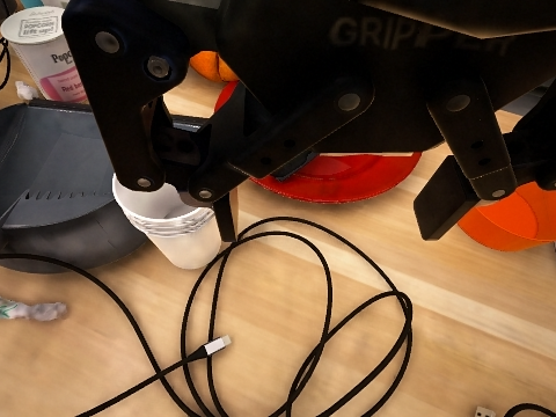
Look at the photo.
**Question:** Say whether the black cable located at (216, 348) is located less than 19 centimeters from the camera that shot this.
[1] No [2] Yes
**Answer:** 1

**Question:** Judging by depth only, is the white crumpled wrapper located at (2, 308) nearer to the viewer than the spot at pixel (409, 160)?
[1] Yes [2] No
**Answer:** 1

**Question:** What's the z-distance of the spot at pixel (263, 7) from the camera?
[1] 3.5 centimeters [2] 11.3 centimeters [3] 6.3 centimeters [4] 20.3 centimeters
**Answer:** 3

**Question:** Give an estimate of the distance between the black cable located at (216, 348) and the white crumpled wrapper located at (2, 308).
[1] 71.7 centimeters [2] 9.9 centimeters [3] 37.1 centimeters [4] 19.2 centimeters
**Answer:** 4

